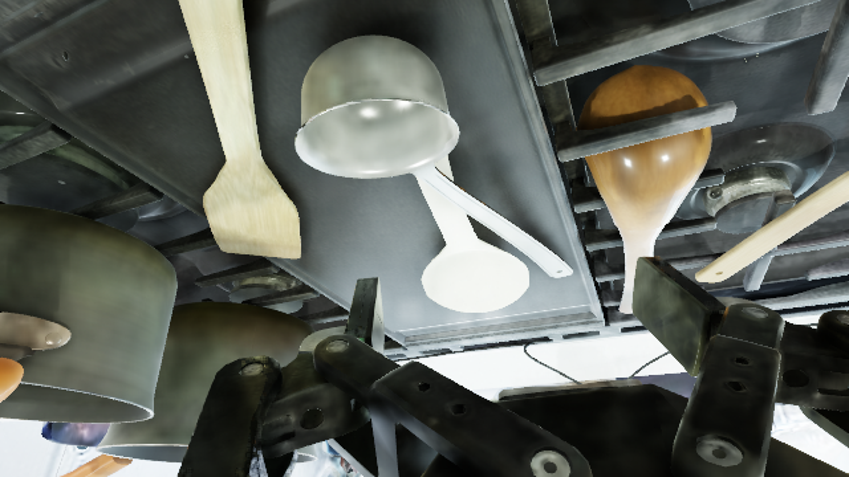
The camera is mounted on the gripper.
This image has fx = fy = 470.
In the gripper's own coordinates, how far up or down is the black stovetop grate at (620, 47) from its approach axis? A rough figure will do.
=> You'd move 8 centimetres up.
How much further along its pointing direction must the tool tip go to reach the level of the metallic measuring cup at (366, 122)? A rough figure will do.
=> About 8 centimetres along the axis.
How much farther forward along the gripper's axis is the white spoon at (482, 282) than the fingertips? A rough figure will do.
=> Looks like 19 centimetres.
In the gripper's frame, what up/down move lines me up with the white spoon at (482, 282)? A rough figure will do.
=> It's 9 centimetres down in the gripper's frame.
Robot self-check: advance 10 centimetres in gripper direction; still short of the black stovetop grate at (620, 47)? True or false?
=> False
